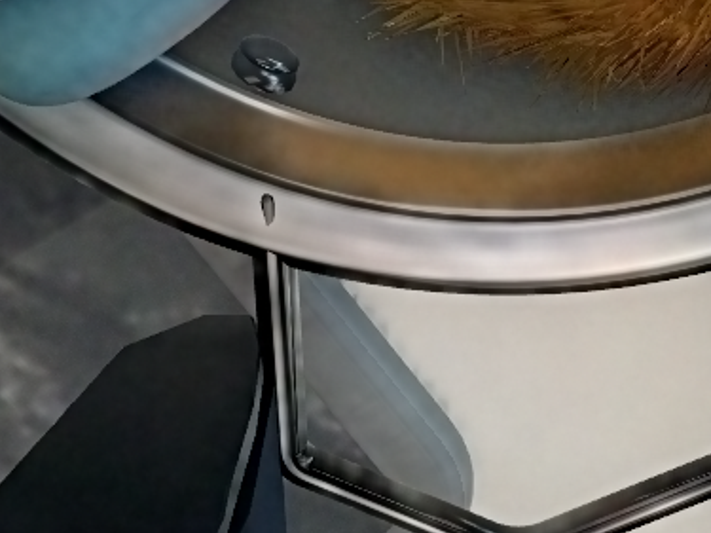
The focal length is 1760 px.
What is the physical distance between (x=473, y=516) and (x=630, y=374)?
58mm

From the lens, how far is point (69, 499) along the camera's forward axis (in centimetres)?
10.6

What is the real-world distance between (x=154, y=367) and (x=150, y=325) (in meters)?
0.060

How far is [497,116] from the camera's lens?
4.74 inches

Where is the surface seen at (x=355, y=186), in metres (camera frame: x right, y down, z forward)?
(0.000, -0.005, 0.117)

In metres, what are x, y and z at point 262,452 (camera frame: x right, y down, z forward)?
(-0.006, 0.012, 0.117)

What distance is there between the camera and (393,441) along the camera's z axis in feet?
0.612

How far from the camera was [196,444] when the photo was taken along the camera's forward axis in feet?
0.368

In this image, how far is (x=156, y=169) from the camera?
0.383 feet

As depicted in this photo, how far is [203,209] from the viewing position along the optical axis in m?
0.118

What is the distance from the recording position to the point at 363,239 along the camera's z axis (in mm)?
118

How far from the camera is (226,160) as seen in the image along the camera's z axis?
4.57 inches

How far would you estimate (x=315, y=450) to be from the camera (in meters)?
0.130

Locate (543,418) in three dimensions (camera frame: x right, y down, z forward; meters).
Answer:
(0.020, 0.016, 0.189)
